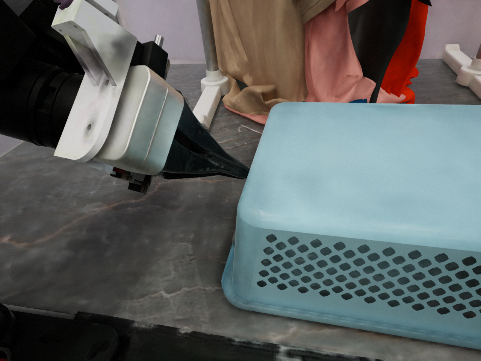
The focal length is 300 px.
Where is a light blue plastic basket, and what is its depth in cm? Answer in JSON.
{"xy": [382, 182], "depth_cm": 20.0}
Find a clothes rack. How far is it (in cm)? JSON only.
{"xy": [206, 101], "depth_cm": 52.2}
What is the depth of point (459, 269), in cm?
16.9
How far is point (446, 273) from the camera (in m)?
0.173
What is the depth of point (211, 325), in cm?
21.9
